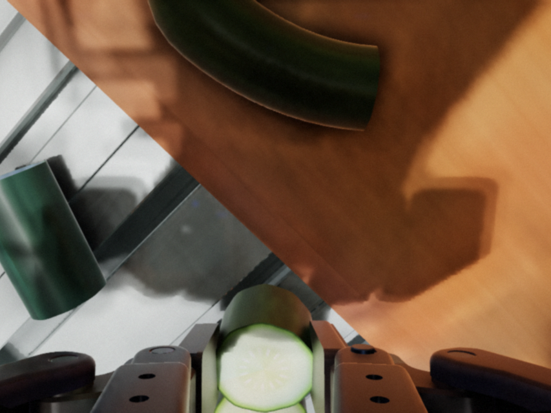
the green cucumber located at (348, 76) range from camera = 115mm
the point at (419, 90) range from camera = 139mm
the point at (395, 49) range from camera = 136mm
